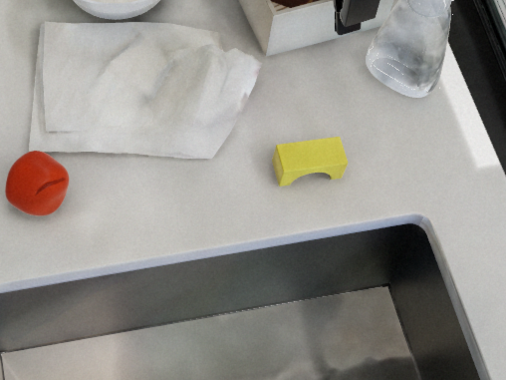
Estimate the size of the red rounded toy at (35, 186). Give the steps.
Physical size: about 5.6 cm
Edges: (23, 211), (50, 156)
Size in pixels = sqrt((50 - 23)^2 + (211 - 156)^2) = 61 px
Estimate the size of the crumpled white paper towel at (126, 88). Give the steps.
Physical size: about 21.1 cm
Edges: (35, 84), (249, 94)
Size in pixels = sqrt((249 - 35)^2 + (94 - 84)^2) = 214 px
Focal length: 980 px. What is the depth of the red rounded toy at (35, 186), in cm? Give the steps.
Depth = focal length * physical size / size in pixels = 980 * 5.6 / 61 = 90.0 cm
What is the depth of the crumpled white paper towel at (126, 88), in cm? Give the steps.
Depth = focal length * physical size / size in pixels = 980 * 21.1 / 214 = 96.6 cm
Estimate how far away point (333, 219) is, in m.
0.891
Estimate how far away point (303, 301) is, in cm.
103.4
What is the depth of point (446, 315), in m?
0.896
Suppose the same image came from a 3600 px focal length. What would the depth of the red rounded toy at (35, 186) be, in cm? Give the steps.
Depth = focal length * physical size / size in pixels = 3600 * 5.6 / 61 = 330.5 cm
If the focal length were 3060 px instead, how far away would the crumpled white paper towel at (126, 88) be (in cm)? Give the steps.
Depth = focal length * physical size / size in pixels = 3060 * 21.1 / 214 = 301.7 cm
